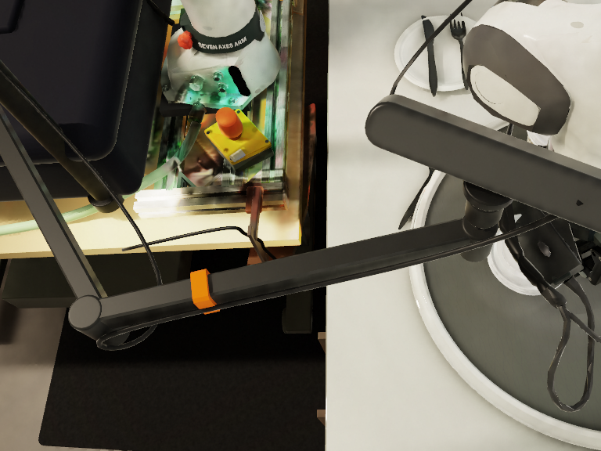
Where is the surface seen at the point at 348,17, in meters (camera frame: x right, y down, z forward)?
(0.081, -0.348, 0.999)

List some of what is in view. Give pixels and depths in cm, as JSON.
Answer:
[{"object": "black knife", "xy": [430, 64], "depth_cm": 90.9}]

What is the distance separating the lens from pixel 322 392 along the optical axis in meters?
1.588

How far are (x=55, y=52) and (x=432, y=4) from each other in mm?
619

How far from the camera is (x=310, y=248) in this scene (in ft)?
5.538

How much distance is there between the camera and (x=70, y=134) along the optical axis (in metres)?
0.897

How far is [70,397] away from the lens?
1692mm

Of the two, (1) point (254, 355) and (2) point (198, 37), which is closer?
(2) point (198, 37)

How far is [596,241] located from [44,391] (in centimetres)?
159.7

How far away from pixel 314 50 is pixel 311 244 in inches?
31.00

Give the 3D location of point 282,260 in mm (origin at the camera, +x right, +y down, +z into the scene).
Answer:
(-14, 26, 443)

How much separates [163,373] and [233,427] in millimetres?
257

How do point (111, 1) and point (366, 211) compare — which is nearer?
point (366, 211)

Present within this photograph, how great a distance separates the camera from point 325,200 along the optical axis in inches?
72.36

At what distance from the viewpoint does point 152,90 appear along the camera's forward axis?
3.673ft

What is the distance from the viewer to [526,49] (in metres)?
0.448

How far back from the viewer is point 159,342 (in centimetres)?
172.2

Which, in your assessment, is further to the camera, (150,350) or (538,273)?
(150,350)
